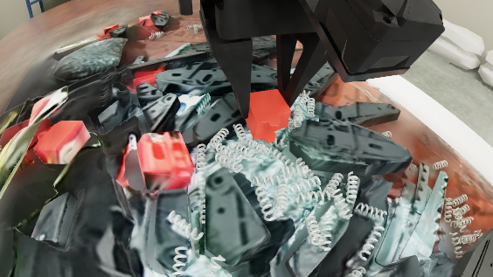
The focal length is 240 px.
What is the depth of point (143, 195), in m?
0.136
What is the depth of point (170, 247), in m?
0.103
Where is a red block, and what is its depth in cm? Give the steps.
Location: (271, 111)
Opposite edges: (249, 111), (288, 118)
Size in pixels = √((288 - 249)² + (118 - 111)²) = 40 px
True size ≈ 3.0 cm
Distance = focal length × true size / size in pixels = 240 × 3.0 / 40 = 18.0 cm
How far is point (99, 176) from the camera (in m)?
0.120
